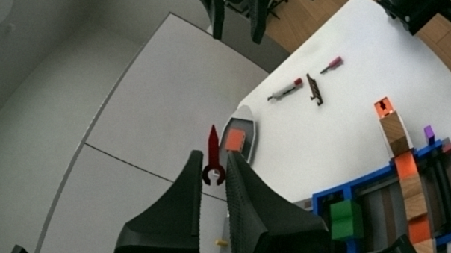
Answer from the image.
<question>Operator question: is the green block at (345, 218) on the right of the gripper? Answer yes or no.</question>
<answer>Yes.</answer>
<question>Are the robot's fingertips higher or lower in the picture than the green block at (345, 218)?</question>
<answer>Higher.</answer>
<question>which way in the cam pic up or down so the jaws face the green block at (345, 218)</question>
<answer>down</answer>
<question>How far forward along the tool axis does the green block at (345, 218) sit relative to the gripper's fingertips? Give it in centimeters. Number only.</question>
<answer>1.9</answer>
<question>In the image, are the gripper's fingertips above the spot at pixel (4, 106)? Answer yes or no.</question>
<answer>No.</answer>
